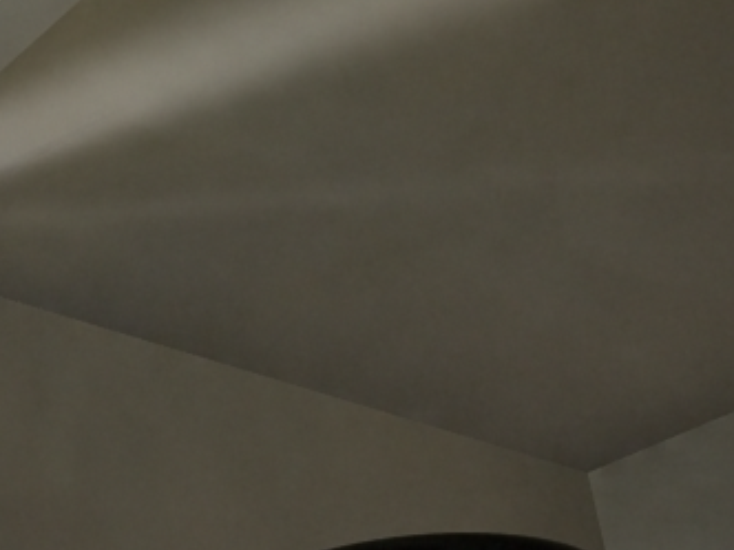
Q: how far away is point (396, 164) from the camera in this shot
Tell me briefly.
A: 311 mm.
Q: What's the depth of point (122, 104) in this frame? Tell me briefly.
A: About 278 mm from the camera.
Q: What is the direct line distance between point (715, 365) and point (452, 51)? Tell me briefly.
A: Close to 184 mm.
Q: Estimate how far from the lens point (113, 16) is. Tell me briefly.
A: Around 256 mm.
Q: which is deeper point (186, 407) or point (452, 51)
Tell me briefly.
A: Point (186, 407) is the more distant one.
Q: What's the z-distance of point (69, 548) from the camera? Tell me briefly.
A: Around 317 mm.
